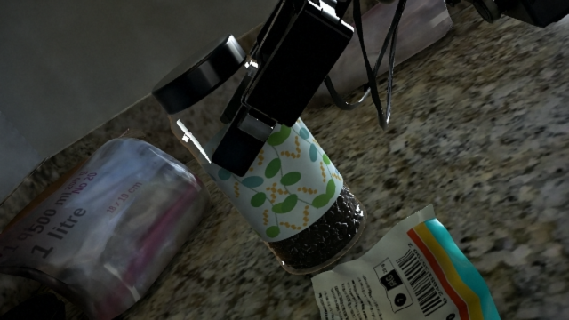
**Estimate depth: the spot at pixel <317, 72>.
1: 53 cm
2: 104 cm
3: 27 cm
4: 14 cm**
3: 27 cm

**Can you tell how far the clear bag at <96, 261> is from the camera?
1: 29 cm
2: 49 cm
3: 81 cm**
2: 49 cm

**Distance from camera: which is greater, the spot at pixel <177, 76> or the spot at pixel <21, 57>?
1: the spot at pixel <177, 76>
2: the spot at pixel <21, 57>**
2: the spot at pixel <21, 57>

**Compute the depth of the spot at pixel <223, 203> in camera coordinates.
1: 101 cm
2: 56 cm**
2: 56 cm

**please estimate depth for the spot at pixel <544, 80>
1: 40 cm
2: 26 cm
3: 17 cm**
1: 40 cm

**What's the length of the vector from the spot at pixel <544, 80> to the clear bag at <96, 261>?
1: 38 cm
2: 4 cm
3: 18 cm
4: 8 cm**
1: 38 cm

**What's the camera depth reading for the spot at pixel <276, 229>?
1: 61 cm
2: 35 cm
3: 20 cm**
2: 35 cm

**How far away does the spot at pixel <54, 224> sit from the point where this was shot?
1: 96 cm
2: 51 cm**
2: 51 cm

